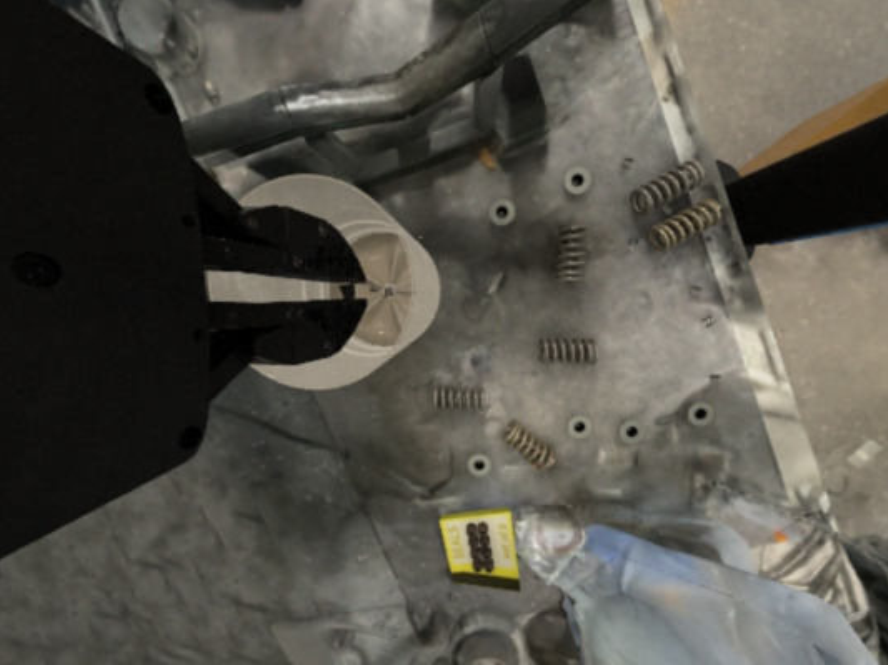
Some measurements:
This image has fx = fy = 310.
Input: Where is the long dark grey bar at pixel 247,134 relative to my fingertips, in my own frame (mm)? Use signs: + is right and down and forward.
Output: -72, -102, 11
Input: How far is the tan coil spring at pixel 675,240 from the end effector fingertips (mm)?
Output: 288
